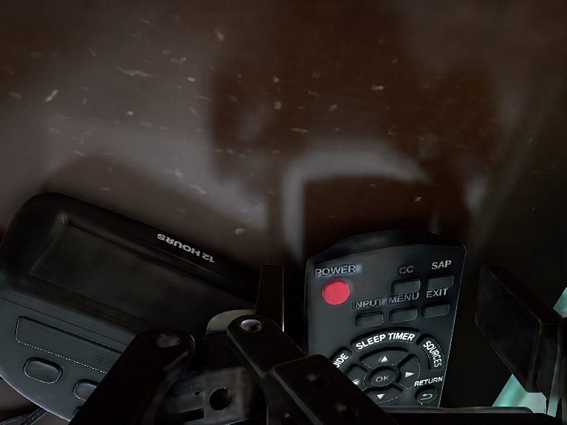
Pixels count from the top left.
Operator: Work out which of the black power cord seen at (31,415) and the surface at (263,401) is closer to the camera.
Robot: the surface at (263,401)
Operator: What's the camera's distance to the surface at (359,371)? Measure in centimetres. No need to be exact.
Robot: 16 cm
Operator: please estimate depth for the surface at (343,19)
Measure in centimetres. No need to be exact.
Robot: 13 cm
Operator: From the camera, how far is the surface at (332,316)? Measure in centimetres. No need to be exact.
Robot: 15 cm
